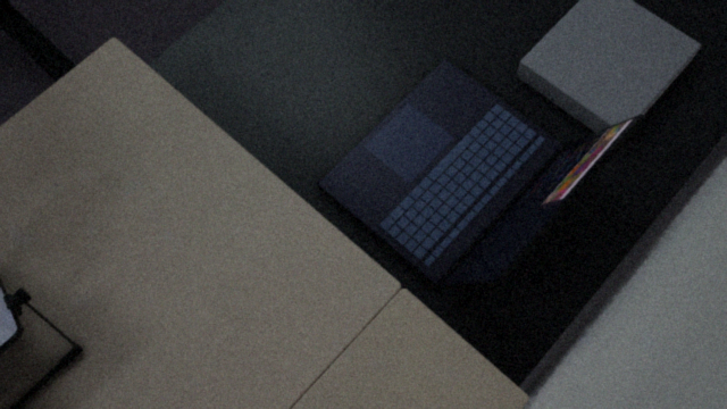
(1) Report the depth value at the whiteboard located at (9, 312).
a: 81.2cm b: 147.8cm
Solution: a
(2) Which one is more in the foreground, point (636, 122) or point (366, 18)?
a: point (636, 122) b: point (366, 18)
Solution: a
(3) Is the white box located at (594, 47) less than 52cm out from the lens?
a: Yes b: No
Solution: b
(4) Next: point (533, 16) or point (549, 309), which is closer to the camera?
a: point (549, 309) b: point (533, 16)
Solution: a
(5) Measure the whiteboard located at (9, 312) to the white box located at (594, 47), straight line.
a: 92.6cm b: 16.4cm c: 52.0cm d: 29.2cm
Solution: a
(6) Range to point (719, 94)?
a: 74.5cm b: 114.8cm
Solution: b
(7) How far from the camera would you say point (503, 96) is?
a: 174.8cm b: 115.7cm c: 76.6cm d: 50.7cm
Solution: b
